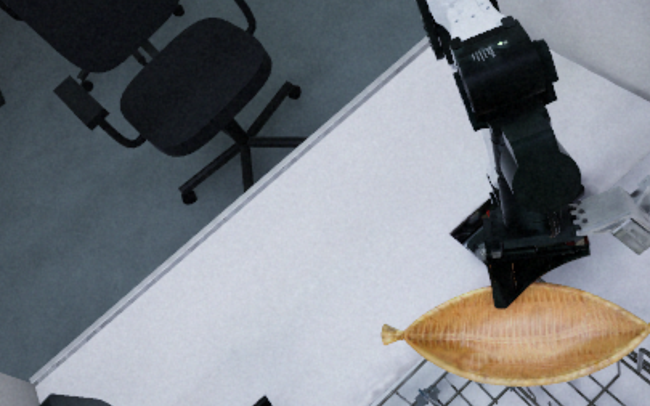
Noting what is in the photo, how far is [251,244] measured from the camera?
3.917 feet

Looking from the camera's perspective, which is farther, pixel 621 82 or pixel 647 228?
pixel 621 82

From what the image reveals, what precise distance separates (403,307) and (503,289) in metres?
0.366

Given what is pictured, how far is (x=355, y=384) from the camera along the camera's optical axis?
3.178 ft

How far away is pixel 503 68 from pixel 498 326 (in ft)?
0.963

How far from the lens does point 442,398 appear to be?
904 millimetres

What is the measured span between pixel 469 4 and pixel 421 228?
0.506 m

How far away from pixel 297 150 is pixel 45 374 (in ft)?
2.247

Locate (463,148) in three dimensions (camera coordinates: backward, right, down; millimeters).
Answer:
(-1112, 253, -100)

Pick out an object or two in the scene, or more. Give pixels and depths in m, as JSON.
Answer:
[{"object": "orange leaf shaped plate", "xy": [536, 328], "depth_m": 0.659}]

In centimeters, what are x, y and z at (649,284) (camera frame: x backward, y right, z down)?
(-86.7, 46.8, 11.8)

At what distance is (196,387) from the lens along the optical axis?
1081mm

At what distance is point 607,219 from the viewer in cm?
56.9

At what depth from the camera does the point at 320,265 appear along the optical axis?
1107 millimetres

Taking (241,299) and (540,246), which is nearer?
(540,246)

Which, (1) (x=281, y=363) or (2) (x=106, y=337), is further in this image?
(2) (x=106, y=337)

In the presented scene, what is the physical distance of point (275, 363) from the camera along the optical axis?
1044 millimetres

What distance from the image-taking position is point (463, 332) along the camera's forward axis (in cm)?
67.7
